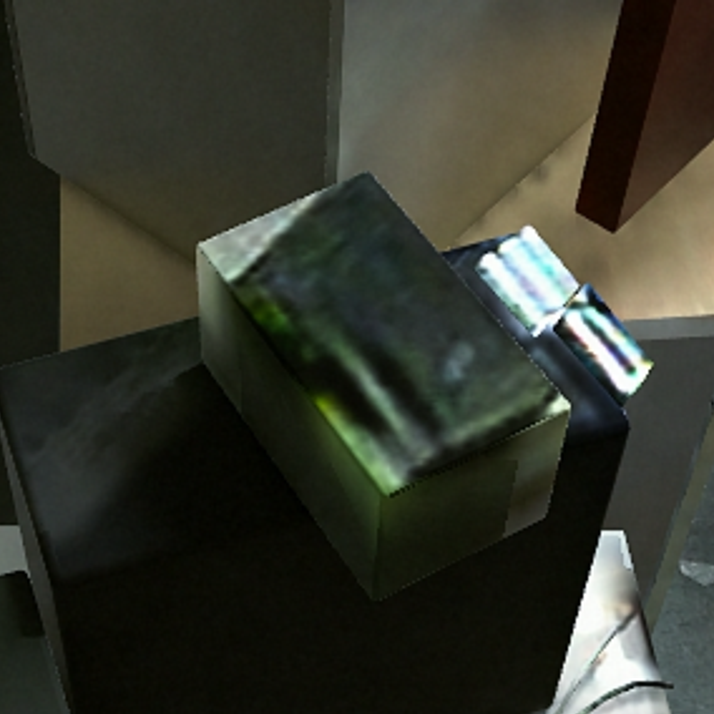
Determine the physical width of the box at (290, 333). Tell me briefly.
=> Just about 0.17 m.
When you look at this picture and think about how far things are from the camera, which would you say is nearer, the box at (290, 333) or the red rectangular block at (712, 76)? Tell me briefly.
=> The nearer one is the box.
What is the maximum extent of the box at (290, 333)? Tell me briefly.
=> Roughly 0.25 m.
